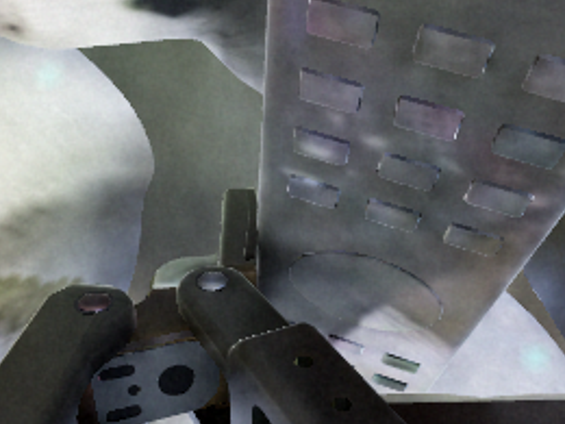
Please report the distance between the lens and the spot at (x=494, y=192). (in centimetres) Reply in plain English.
That's 10.4cm.
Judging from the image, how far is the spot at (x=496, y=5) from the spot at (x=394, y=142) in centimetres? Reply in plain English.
Just about 2.8cm.
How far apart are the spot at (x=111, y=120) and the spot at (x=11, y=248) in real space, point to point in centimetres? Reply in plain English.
Around 3.2cm, point to point.
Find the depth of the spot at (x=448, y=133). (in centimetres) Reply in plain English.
It's roughly 9.7cm from the lens.
